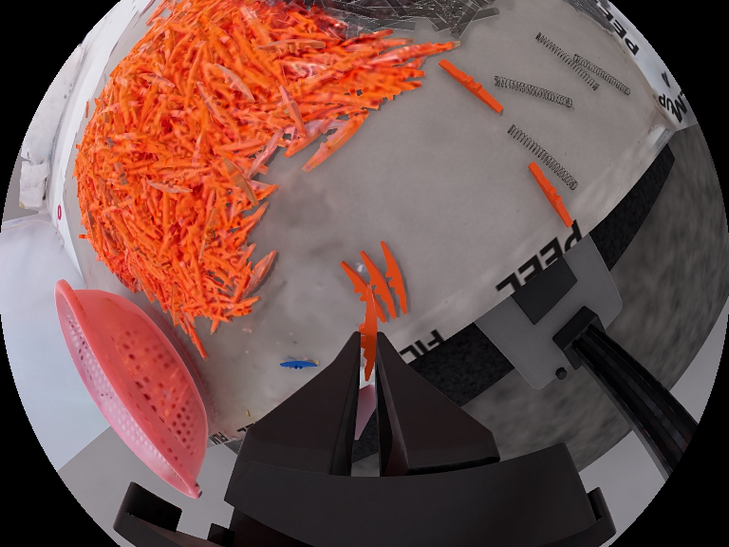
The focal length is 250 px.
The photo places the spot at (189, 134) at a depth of 14.4 cm.
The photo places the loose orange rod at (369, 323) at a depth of 10.8 cm.
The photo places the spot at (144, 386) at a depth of 14.2 cm.
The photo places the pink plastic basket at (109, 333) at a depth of 13.6 cm.
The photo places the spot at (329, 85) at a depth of 13.3 cm.
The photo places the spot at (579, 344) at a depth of 51.1 cm.
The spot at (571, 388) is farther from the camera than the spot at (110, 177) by 74.0 cm.
